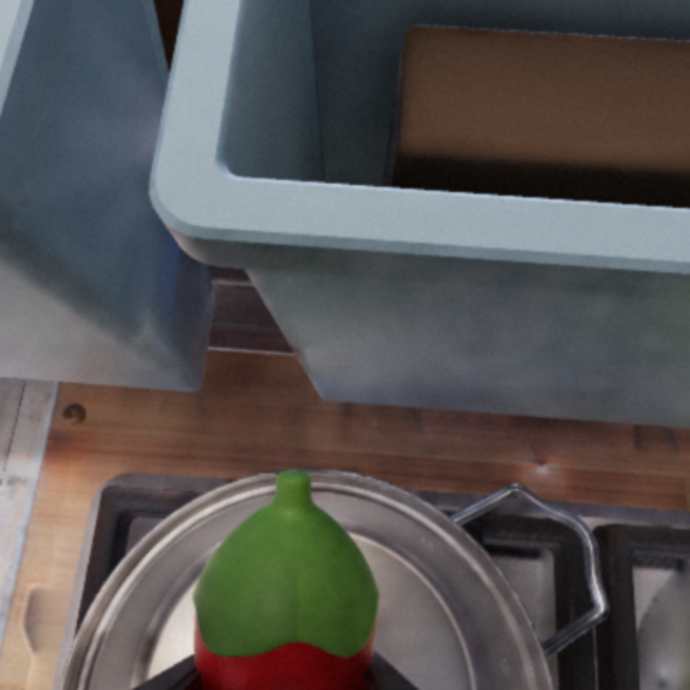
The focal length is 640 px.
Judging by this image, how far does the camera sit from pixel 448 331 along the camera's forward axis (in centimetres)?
7.4

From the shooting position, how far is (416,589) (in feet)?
0.52

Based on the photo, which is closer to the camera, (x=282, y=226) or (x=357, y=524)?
(x=282, y=226)

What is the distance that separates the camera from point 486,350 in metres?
0.08

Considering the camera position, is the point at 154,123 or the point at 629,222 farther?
the point at 154,123

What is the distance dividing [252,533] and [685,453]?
0.563ft

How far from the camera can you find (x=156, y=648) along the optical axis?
5.97 inches

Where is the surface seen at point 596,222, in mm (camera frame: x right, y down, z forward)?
(16, -8, 42)

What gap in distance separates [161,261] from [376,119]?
42mm

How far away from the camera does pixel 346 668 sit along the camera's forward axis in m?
0.08

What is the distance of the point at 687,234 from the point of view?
0.137ft

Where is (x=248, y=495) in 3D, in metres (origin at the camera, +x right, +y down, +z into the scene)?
(-0.022, 0.034, 0.141)

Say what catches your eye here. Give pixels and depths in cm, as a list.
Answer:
- red pepper (322, 594): 8.1 cm

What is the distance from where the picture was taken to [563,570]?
0.17 meters

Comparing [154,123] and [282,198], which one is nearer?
[282,198]

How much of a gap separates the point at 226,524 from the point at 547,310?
0.361ft

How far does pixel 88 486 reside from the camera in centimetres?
19.6

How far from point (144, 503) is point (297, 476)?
10.4cm
